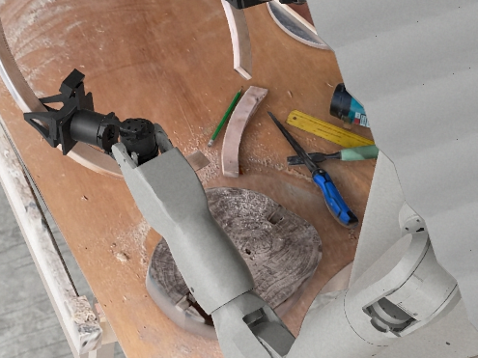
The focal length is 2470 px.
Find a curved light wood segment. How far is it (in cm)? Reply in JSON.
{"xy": [251, 97], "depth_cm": 475.4}
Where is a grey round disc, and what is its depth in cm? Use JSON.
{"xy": [304, 32], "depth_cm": 486.0}
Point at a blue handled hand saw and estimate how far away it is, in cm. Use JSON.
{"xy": [337, 207], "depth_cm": 460.4}
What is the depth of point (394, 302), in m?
3.840
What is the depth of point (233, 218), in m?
4.538
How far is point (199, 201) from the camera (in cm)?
418.1
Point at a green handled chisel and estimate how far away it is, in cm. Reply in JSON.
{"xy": [352, 155], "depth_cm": 467.8}
